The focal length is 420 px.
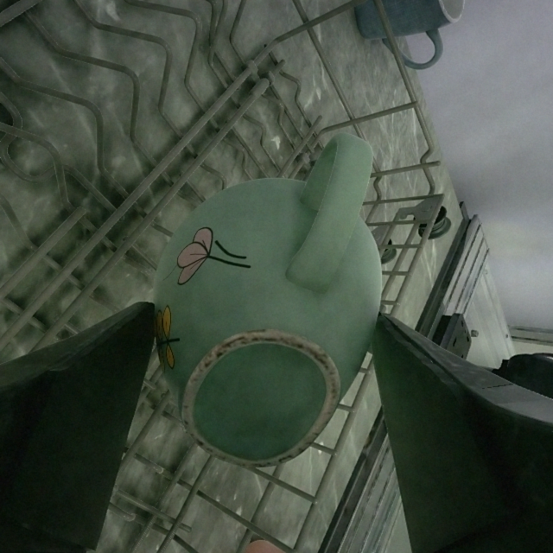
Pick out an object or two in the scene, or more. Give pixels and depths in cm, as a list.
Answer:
- dark wire dish rack [430,225]: 34.8 cm
- green teacup [282,336]: 10.4 cm

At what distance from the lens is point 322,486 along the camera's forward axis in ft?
0.815

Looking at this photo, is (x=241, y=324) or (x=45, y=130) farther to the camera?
(x=45, y=130)

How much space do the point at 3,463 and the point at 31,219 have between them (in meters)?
0.178

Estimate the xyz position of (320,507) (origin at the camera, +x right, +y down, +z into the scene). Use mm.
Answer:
(44, 228, 415)

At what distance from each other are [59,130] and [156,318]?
0.492 feet

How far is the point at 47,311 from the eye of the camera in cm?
22.8

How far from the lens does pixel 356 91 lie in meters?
0.432

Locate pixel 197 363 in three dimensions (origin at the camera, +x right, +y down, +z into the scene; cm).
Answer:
(-2.1, 2.3, 11.0)

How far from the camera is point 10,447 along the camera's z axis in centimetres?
7.6

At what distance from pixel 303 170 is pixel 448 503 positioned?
0.316m

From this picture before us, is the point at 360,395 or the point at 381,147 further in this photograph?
the point at 381,147

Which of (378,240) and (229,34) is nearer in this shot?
(229,34)

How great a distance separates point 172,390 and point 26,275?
0.460 feet

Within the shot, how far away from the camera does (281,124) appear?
346 mm

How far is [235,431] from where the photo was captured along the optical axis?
122mm

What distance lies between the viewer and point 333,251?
0.109 meters

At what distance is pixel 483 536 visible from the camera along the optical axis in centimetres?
8.1
